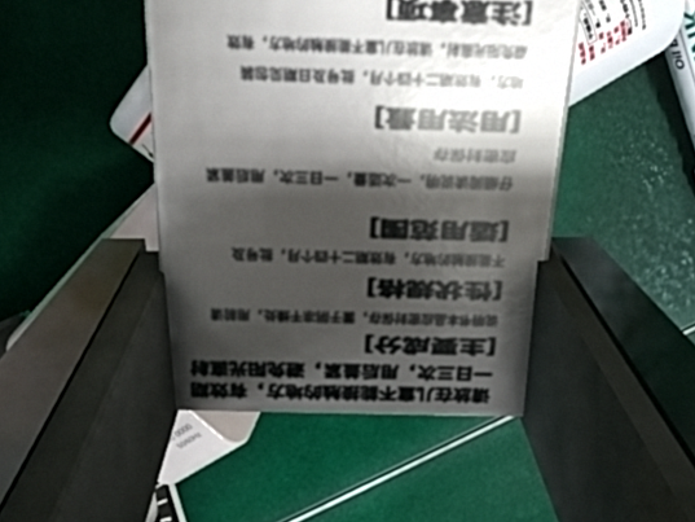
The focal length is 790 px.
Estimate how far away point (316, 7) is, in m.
0.062
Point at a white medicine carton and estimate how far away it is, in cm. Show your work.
Pixel: (375, 137)
Edges: (147, 55), (574, 55)
Size in the image = 574 - 147 = 427 px
Physical size ≈ 3.4 cm
Depth = focal length · physical size / size in the image = 790 · 3.4 / 427 = 6.3 cm
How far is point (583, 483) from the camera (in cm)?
5.7
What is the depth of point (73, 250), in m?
0.187
